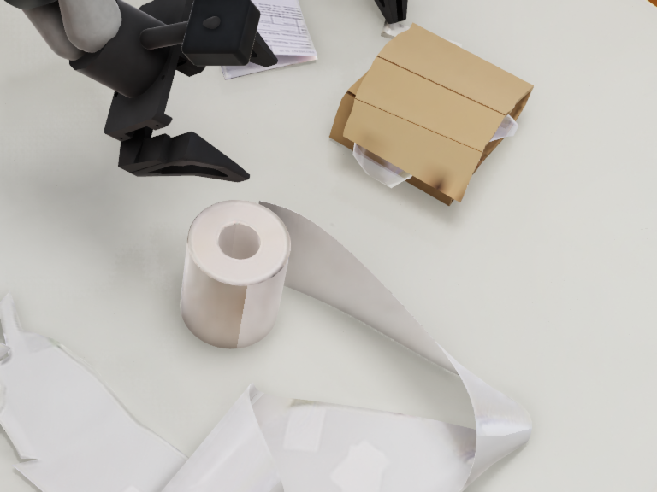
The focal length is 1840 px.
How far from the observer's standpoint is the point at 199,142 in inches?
49.21

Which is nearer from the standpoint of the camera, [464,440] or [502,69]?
[464,440]

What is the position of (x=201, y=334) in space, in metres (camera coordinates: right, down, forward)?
(-0.092, 0.064, 1.340)

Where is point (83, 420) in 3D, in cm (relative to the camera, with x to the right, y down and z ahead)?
(-17.2, 12.3, 129.5)

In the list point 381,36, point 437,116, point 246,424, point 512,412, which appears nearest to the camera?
point 246,424

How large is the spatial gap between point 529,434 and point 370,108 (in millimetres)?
280

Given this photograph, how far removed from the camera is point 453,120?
141.2 centimetres

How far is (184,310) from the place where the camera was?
1.34 metres

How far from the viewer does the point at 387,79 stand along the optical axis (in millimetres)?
1423

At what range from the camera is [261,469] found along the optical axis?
121.5cm

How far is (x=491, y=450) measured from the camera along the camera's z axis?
1.28 metres

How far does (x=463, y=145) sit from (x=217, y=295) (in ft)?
0.79

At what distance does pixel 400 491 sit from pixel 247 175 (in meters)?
0.25

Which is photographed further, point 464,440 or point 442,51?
point 442,51

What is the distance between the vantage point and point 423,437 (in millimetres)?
1324

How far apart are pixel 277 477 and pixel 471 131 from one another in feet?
1.11

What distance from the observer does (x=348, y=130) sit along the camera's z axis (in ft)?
4.65
